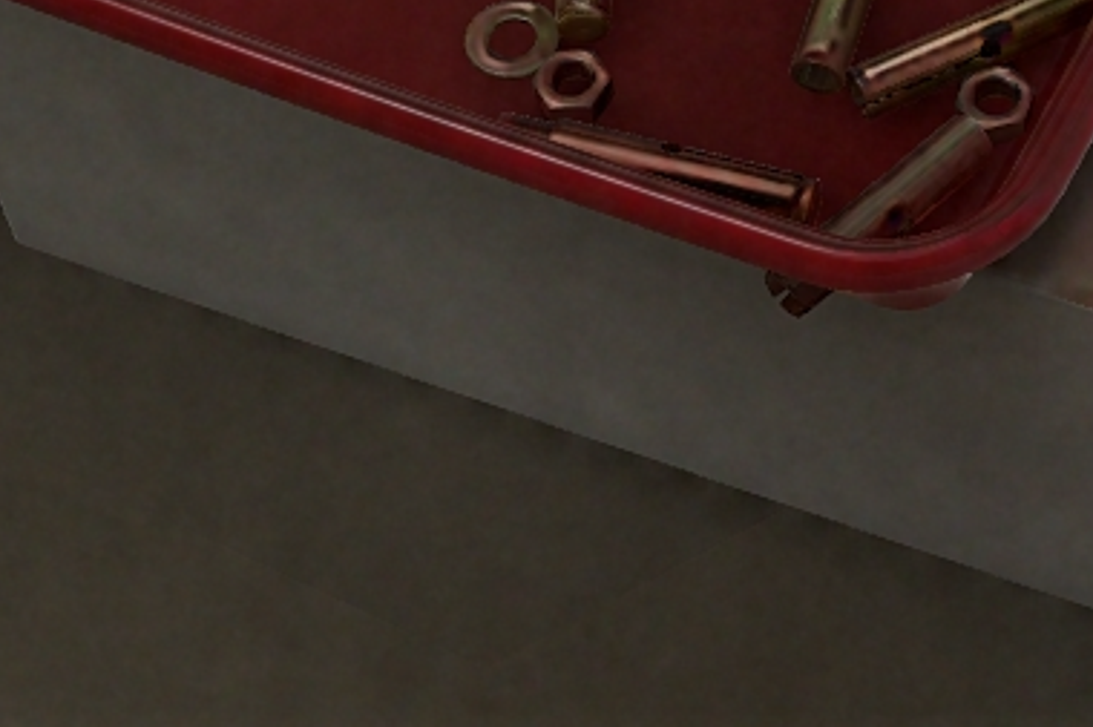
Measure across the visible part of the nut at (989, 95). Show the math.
Real span ≈ 1.3 cm
Edges: (966, 75), (1026, 126)
Span in pixels = √((1026 − 966)² + (126 − 75)²) = 79 px
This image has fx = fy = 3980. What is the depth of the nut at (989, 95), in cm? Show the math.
Distance from the camera = focal length × real span ÷ span in pixels = 3980 × 1.3 ÷ 79 = 65.5 cm
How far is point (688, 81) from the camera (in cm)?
66.3
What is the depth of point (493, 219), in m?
0.695
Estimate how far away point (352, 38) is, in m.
0.678
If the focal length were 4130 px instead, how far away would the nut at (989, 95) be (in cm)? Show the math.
Distance from the camera = focal length × real span ÷ span in pixels = 4130 × 1.3 ÷ 79 = 68.0 cm
